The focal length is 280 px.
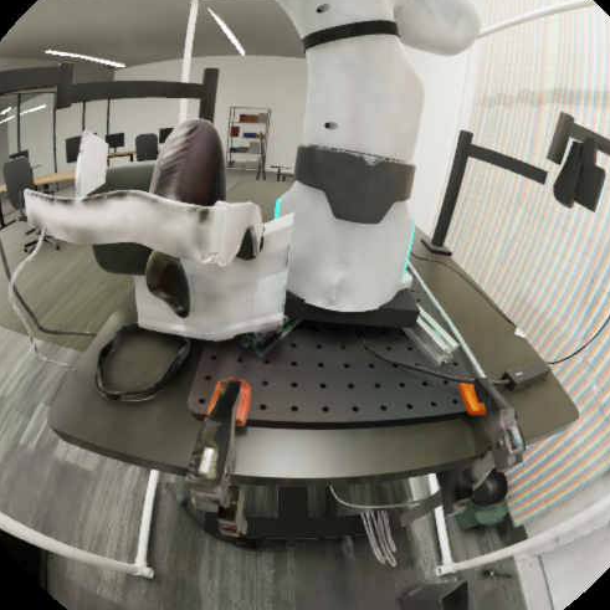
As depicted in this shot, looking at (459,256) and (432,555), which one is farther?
(459,256)

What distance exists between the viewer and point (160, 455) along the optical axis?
173mm

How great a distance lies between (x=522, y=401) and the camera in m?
0.239

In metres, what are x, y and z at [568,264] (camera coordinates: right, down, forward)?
(0.863, -0.122, 0.612)

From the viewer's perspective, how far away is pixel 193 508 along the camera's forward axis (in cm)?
77.3

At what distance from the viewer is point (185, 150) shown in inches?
4.68

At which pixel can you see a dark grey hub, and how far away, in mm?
[521, 374], 255 mm

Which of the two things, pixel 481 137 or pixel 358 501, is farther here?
pixel 481 137

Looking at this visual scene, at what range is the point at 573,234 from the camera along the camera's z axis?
0.580 meters

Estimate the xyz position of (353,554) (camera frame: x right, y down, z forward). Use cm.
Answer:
(15.8, 88.5, 69.2)

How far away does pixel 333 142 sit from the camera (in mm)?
196

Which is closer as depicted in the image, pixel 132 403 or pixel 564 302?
pixel 132 403

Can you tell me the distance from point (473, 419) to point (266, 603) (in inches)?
37.28

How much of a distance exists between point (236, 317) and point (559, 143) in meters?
0.586

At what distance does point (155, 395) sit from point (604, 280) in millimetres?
1042

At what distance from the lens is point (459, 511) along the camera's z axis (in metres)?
0.193

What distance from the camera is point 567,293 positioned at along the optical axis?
2.030 feet

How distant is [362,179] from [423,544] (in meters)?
1.195
